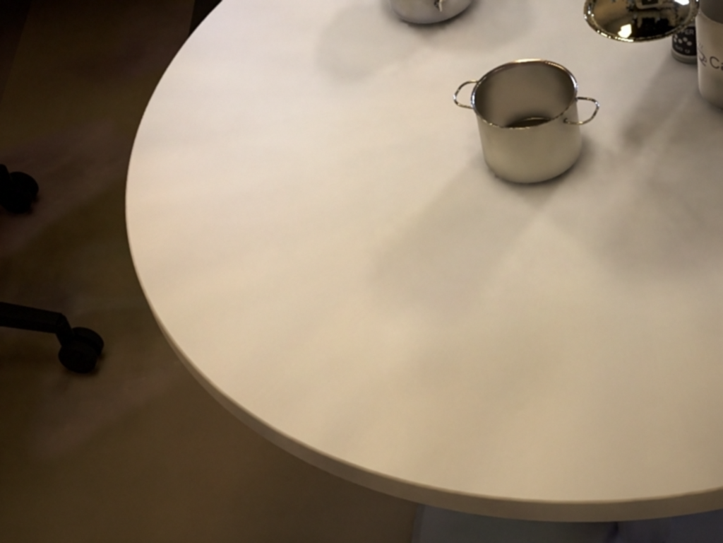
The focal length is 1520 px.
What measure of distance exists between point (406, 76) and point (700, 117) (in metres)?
0.29

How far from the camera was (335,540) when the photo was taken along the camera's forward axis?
2028 millimetres

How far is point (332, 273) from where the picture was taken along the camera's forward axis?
133.0 centimetres

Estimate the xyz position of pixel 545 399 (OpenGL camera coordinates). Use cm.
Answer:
(14.4, -10.0, -118.9)

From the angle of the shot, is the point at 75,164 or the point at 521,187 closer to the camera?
the point at 521,187

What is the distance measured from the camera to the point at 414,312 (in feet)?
4.20

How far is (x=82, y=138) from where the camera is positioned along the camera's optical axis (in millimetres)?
2734

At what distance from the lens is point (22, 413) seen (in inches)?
90.42

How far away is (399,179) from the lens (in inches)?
55.03

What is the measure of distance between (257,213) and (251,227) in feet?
0.06

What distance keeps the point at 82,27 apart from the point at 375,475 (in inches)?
78.59

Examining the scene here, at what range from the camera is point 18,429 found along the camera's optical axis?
227.5 centimetres

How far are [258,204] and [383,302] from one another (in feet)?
0.61

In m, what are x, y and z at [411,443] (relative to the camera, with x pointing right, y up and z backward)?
(0.039, -0.134, -1.184)

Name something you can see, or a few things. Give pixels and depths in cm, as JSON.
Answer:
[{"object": "tall silver pot", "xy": [516, 111], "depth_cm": 141.1}, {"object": "office chair", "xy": [82, 353], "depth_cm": 228.8}]

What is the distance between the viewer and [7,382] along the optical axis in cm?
234.7

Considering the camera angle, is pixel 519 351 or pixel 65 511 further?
pixel 65 511
